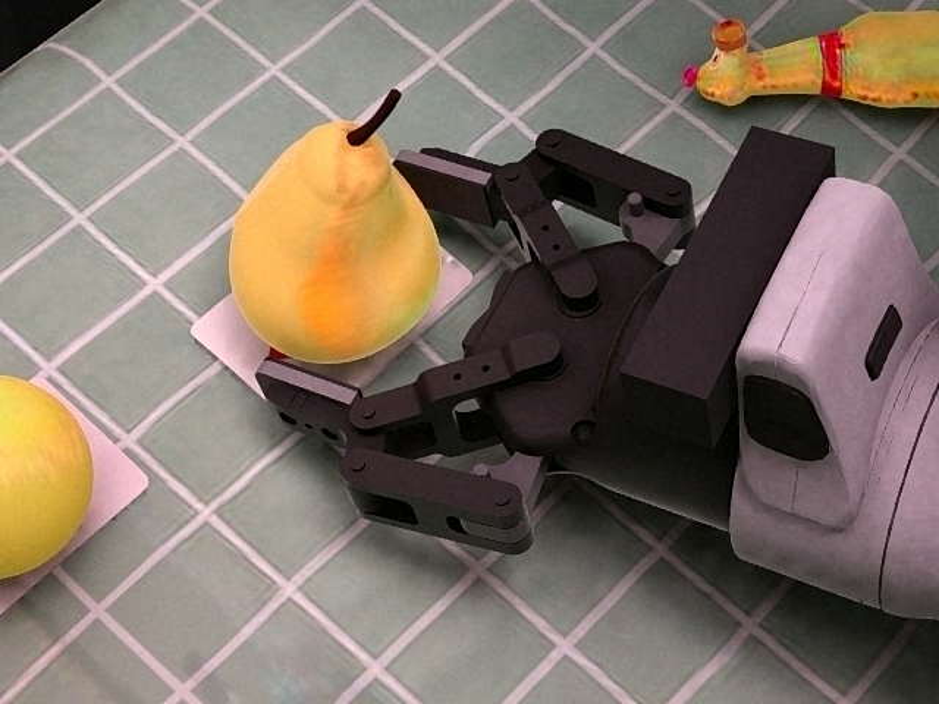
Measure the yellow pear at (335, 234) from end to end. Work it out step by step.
Physical size ~ 6.6 cm
Edge pixels: (229, 261), (426, 211)
Apparent size = sqrt((426 - 229)**2 + (261 - 211)**2) = 203 px
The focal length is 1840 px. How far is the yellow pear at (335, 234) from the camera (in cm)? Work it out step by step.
Depth = focal length * physical size / apparent size = 1840 * 6.6 / 203 = 59.8 cm
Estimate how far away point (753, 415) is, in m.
0.496
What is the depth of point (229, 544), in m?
0.599
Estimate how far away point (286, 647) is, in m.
0.584
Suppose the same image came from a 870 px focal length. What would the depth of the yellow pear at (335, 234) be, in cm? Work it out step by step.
Depth = focal length * physical size / apparent size = 870 * 6.6 / 203 = 28.3 cm
